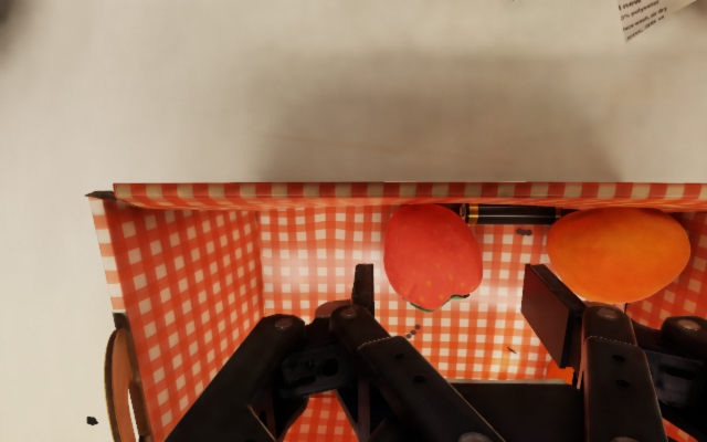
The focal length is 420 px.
**Question:** Using depth, how far is pixel x=498, y=55 from pixel x=467, y=366? I need it in m.
**Answer:** 0.180

**Question:** Tell me how far into the scene pixel x=435, y=108 sits, measured from the camera. I need it in m.
**Answer:** 0.224

**Question:** What distance is pixel x=498, y=349 from the camera at? I need it in m.
**Answer:** 0.251

**Question:** Tell me if pixel x=128, y=440 is farther away than the red fruit at x=449, y=264. Return a boolean.
**Answer:** false

**Question:** Distance of the orange fruit at x=643, y=250 from camera < 0.39m? Return a boolean.
**Answer:** true

**Question:** Please determine whether pixel x=123, y=20 is closer to the camera than pixel x=467, y=366. Return a boolean.
**Answer:** true

**Question:** How far does the camera sit from pixel x=498, y=55? I need it in m.
**Answer:** 0.215

